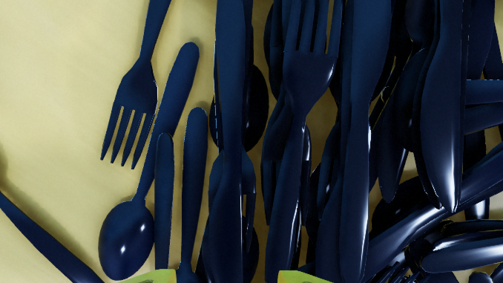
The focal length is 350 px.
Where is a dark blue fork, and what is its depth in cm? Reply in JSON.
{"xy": [142, 93], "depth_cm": 19.0}
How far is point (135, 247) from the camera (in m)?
0.195
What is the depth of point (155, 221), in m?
0.195
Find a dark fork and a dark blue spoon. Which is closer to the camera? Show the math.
Dark fork: pixel (248, 189), depth ~ 17.2 cm
Dark blue spoon: pixel (127, 256), depth ~ 19.6 cm
Depths: 17.2 < 19.6
Closer: dark fork
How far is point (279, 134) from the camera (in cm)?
16.8
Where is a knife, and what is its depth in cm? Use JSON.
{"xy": [227, 44], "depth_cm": 16.2}
